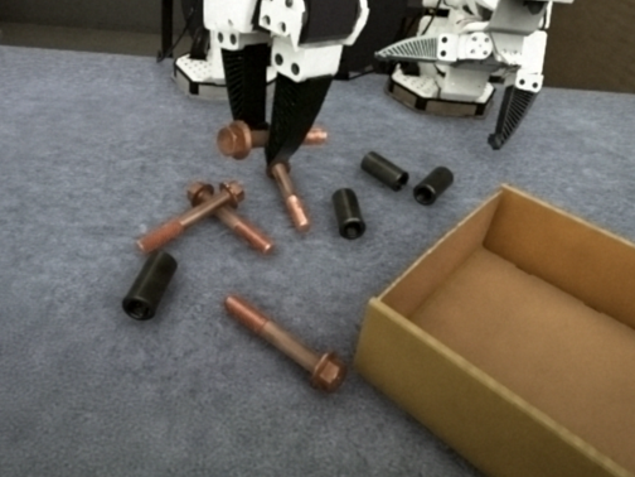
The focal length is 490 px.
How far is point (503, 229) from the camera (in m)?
0.313
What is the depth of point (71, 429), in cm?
20.7
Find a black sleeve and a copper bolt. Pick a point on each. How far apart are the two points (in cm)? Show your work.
Black sleeve: at (153, 284), depth ≈ 25.5 cm
Copper bolt: at (233, 136), depth ≈ 23.7 cm
Gap in the image plane ≈ 8.7 cm
Depth gap = 25.5 - 23.7 = 1.8 cm
Straight-line distance = sqrt(gap in the image plane^2 + depth gap^2) = sqrt(8.7^2 + 1.8^2) = 8.9 cm
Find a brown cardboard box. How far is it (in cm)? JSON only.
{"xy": [614, 335], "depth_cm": 27.5}
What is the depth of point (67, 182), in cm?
35.1
